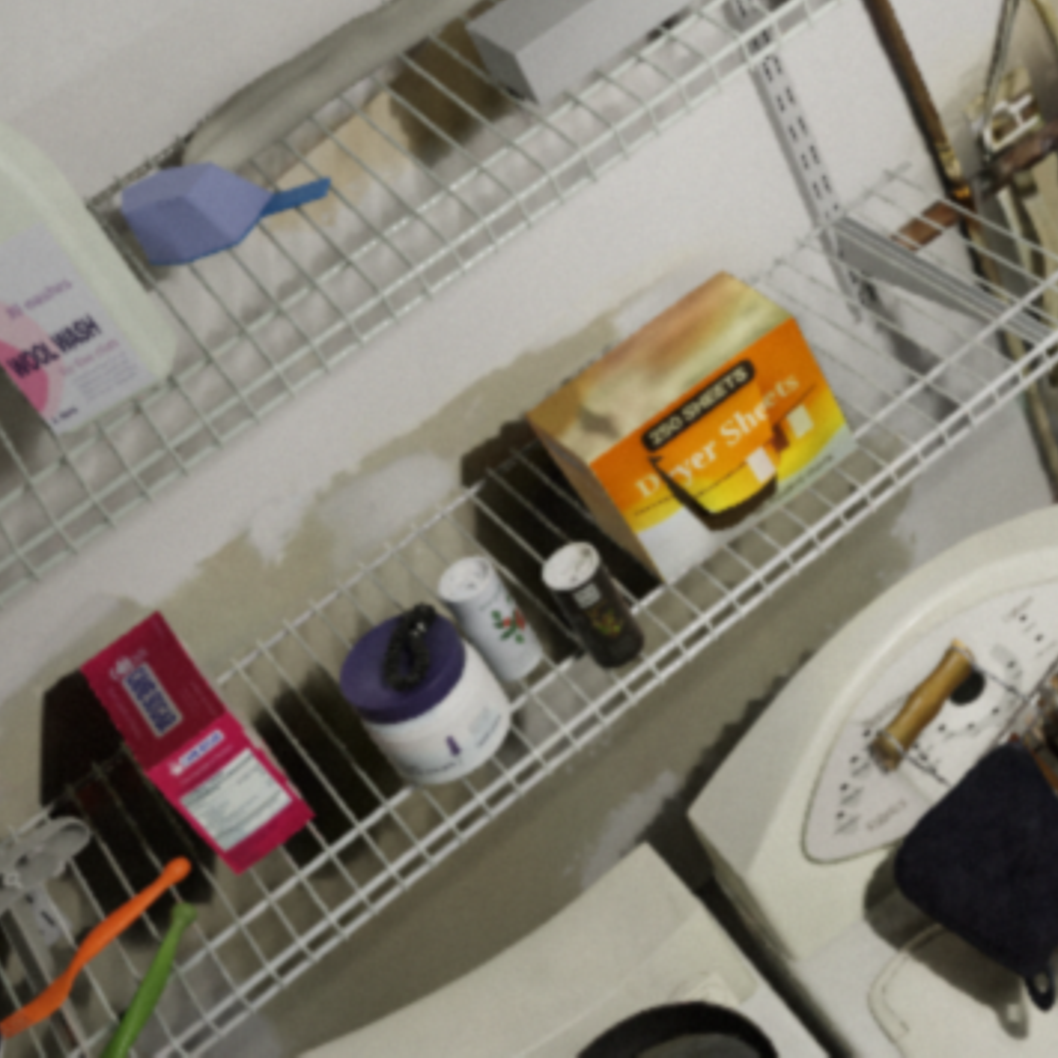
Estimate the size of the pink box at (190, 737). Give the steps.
Actual size ~ 18.9 cm
Edges: (118, 638), (271, 848)
Apparent size = sqrt((271 - 118)**2 + (848 - 638)**2) = 260 px
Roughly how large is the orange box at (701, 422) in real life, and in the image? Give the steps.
Actual size ~ 19.9 cm
Edges: (587, 503), (810, 347)
Apparent size = sqrt((810 - 587)**2 + (503 - 347)**2) = 272 px
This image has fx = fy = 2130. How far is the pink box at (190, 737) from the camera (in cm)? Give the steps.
Depth = focal length * actual size / apparent size = 2130 * 18.9 / 260 = 154.8 cm
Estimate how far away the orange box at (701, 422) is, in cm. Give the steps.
Depth = focal length * actual size / apparent size = 2130 * 19.9 / 272 = 155.8 cm
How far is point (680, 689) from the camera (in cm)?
199.1
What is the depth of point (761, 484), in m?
1.53
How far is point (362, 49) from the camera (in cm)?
145.6
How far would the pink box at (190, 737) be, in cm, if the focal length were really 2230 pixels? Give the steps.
Depth = focal length * actual size / apparent size = 2230 * 18.9 / 260 = 162.1 cm
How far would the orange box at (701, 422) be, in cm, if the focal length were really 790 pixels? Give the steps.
Depth = focal length * actual size / apparent size = 790 * 19.9 / 272 = 57.8 cm
